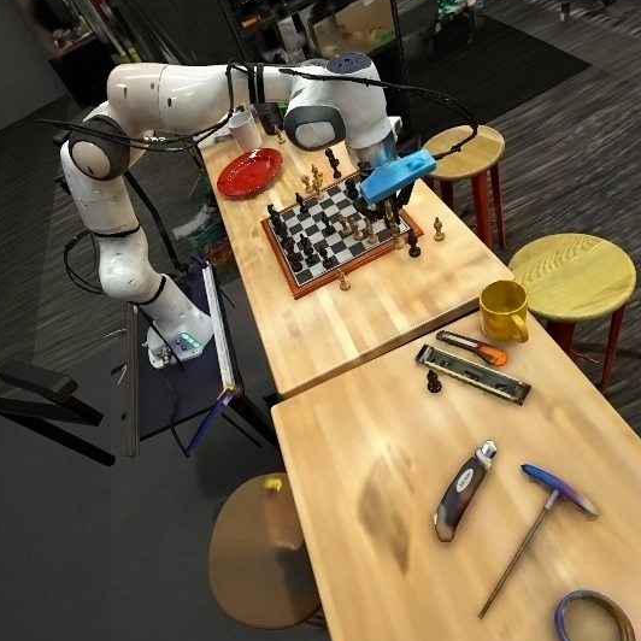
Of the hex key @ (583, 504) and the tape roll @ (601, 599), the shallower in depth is the tape roll.
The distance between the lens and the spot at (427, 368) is 0.928 m.
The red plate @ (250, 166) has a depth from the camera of 1.646 m.
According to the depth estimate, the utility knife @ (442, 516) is 0.730 m from the camera.
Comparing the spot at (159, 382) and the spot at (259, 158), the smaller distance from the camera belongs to the spot at (159, 382).
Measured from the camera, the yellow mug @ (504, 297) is 0.910 m away.
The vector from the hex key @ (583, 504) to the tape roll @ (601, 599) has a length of 0.133 m.
